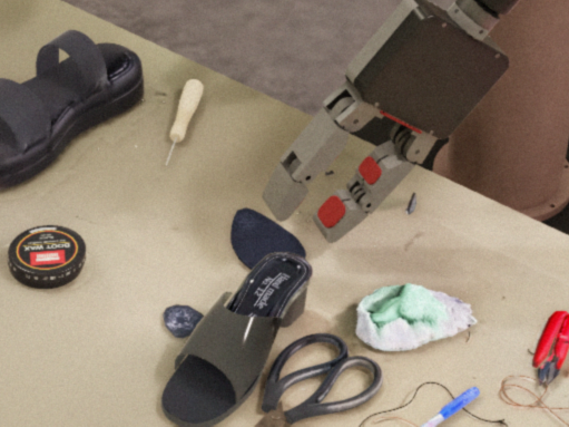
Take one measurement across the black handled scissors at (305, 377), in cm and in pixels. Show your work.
True span ≈ 11.7 cm
Edges: (265, 388), (373, 360)
Apparent span = √((373 − 265)² + (388 − 360)²) = 112 px
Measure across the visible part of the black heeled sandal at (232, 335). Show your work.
True span ≈ 7.5 cm
Edges: (203, 317), (267, 358)
Apparent span = √((267 − 203)² + (358 − 317)²) = 76 px
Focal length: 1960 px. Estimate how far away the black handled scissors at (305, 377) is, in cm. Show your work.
Depth = focal length × true span ÷ apparent span = 1960 × 11.7 ÷ 112 = 204.8 cm
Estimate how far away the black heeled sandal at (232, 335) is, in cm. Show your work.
Depth = focal length × true span ÷ apparent span = 1960 × 7.5 ÷ 76 = 193.4 cm
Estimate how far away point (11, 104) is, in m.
2.147
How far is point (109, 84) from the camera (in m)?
2.247
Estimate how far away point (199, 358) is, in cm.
195.5
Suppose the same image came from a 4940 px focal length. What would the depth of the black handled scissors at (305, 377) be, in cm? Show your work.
Depth = focal length × true span ÷ apparent span = 4940 × 11.7 ÷ 112 = 516.1 cm
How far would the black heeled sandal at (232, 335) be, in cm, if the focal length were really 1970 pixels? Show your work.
Depth = focal length × true span ÷ apparent span = 1970 × 7.5 ÷ 76 = 194.4 cm
